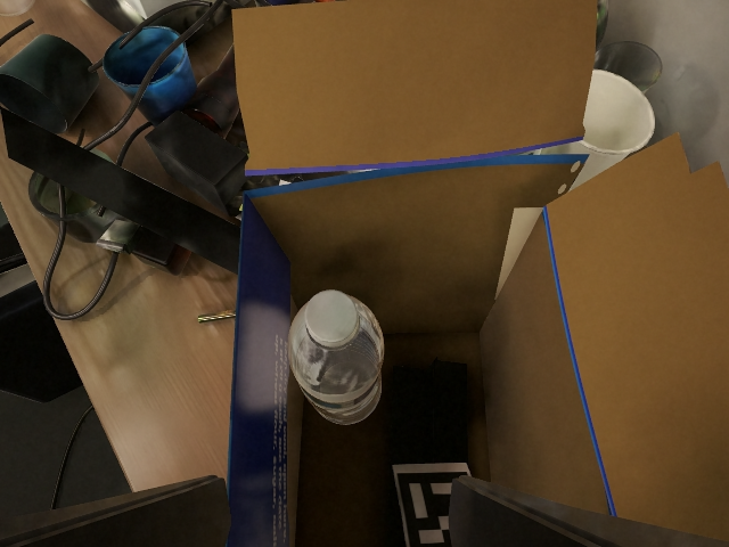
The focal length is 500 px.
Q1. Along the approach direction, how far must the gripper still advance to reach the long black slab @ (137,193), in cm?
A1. approx. 37.1cm

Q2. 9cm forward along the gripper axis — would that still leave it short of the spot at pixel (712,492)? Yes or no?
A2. no

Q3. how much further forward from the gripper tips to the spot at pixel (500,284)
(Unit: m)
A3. approx. 0.251m

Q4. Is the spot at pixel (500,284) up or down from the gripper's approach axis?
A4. down

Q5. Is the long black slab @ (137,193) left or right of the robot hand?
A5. left

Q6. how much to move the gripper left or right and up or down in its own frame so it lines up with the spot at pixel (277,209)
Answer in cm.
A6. 4.4cm left, 1.3cm down

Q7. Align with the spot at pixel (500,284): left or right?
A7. right

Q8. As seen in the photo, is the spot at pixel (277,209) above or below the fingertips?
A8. above

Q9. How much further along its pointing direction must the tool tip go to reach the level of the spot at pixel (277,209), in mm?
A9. approx. 204mm

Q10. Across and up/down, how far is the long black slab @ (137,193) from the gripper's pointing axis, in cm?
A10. 19.7cm left, 5.3cm down

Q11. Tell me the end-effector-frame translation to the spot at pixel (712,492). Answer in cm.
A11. 11.7cm right, 5.9cm down, 5.3cm forward

